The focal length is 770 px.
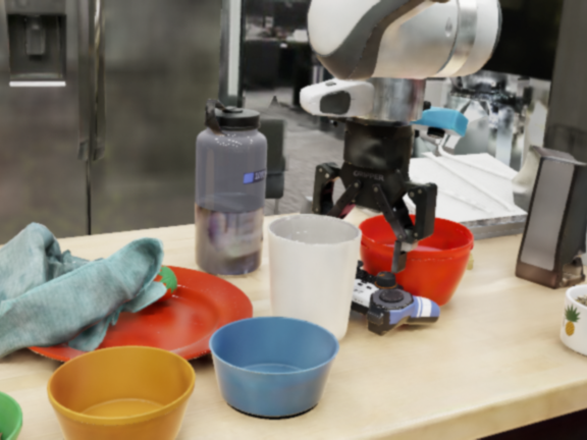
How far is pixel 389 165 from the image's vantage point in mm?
821

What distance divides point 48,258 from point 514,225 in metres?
0.72

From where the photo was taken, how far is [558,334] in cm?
87.8

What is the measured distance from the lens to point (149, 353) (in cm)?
68.3

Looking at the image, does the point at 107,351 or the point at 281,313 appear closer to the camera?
the point at 107,351

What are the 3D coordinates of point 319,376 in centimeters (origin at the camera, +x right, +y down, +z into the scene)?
(2.2, 13.6, 67.3)

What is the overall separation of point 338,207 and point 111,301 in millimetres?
274

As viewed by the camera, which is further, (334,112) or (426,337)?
(426,337)

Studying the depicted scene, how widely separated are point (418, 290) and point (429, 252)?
0.05 m

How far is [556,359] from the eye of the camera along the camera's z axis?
2.692 feet

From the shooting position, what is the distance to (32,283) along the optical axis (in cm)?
74.2

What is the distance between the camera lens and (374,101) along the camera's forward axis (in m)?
0.80

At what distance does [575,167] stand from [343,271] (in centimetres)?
36.8

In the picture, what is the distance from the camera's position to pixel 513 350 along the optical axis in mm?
833

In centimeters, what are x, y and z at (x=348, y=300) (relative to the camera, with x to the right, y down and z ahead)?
(5.7, 8.5, 81.2)

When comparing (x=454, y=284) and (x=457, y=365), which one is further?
(x=454, y=284)

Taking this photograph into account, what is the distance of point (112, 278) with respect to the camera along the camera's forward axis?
79.2cm
